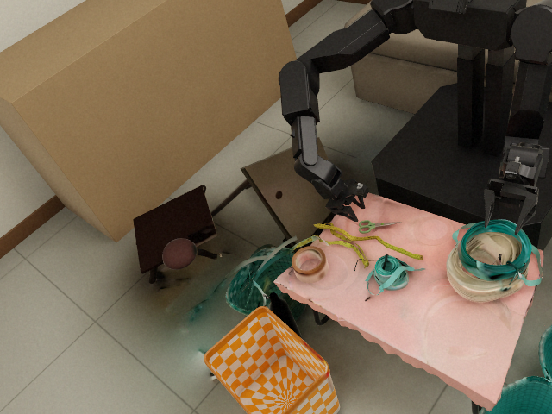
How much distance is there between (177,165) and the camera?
2.392m

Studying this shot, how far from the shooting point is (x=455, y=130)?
1.857m

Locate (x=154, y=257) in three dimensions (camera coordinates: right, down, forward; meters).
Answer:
(-0.445, 0.185, 1.933)

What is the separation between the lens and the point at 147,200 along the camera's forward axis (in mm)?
2341

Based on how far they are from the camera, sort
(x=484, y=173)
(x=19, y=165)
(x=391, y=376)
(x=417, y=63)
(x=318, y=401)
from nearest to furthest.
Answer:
(x=318, y=401) → (x=391, y=376) → (x=484, y=173) → (x=417, y=63) → (x=19, y=165)

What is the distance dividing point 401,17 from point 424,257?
0.676 metres

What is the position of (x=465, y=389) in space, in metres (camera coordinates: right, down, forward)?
(0.446, 0.430, 1.210)

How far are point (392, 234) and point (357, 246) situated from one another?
0.361 feet

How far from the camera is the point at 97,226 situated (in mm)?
2339

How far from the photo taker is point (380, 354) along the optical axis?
1.620 m

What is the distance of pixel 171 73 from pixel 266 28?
1.903ft

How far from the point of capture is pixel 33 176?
2417mm

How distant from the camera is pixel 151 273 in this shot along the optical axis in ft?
6.660

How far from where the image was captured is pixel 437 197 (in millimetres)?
1664

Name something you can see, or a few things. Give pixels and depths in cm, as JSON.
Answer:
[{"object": "brown tape roll", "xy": [296, 260], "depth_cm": 152.4}, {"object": "yellow measuring tape", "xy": [419, 257], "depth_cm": 145.9}, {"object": "small turquoise strip roll", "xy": [383, 271], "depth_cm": 139.9}, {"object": "large teal strip coil", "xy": [520, 264], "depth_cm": 125.3}, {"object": "cream strip coil", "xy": [482, 290], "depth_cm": 127.1}]

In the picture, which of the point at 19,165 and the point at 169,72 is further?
the point at 19,165

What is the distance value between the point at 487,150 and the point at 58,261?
5.957ft

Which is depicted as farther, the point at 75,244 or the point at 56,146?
the point at 75,244
